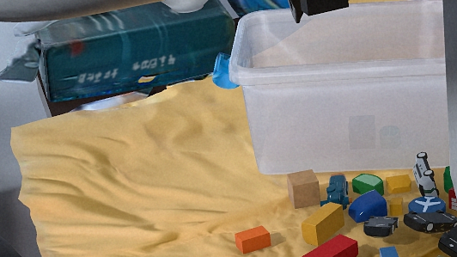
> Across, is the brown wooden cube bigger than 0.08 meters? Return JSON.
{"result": false}
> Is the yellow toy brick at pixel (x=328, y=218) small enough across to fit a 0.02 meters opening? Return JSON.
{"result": false}
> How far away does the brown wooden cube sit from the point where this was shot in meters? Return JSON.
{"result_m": 1.75}
